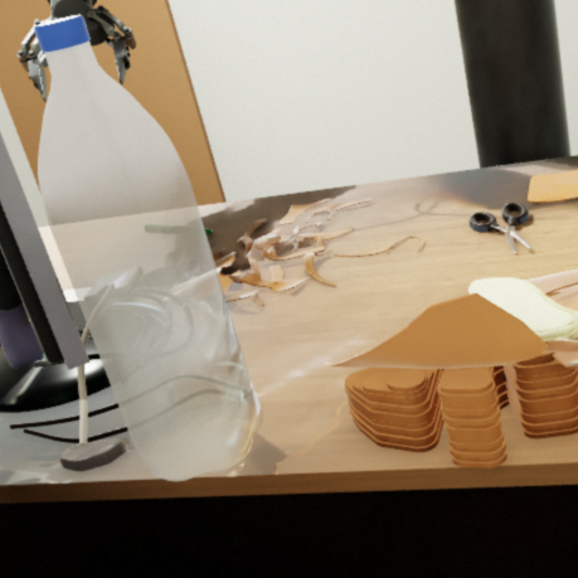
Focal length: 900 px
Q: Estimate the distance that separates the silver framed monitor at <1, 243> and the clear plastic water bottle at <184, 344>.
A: Approximately 177 mm.
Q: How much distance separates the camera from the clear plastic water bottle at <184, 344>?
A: I'd say 623 mm.
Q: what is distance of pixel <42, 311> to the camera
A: It's roughly 723 mm from the lens.
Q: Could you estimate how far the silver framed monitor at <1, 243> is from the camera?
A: It's 699 mm away.
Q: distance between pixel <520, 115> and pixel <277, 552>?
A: Best guess: 712 mm.
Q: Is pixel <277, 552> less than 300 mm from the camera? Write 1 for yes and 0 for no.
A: 0
